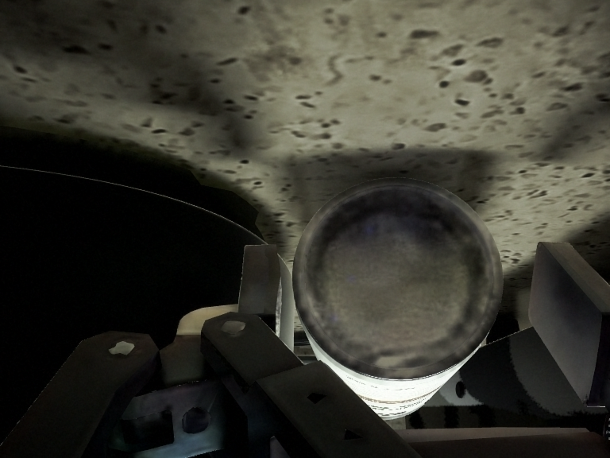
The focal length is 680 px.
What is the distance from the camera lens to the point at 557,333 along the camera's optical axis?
151 mm

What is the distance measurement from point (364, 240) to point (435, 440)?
0.086m

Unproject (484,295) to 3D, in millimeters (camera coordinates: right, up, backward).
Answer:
(44, -16, -168)

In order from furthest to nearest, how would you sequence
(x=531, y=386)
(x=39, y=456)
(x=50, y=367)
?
(x=531, y=386)
(x=50, y=367)
(x=39, y=456)

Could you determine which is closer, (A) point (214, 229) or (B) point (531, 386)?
(A) point (214, 229)

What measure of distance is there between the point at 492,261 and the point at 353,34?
7.4 centimetres

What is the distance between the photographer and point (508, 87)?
0.138 meters

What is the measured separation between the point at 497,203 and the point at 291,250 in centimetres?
7.5

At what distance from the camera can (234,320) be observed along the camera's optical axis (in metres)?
0.121

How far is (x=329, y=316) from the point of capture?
0.171 m

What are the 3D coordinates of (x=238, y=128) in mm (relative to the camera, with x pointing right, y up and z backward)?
(-15, 23, -154)

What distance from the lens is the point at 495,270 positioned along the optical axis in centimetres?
16.8

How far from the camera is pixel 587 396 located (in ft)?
0.447

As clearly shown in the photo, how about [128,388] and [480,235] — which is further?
[480,235]

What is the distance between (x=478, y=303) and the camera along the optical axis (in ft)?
0.551

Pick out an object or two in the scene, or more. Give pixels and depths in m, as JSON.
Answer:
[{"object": "white grey bottle", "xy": [412, 293], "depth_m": 0.175}]

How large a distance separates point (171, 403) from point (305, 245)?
69 mm

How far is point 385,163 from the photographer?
0.173 metres
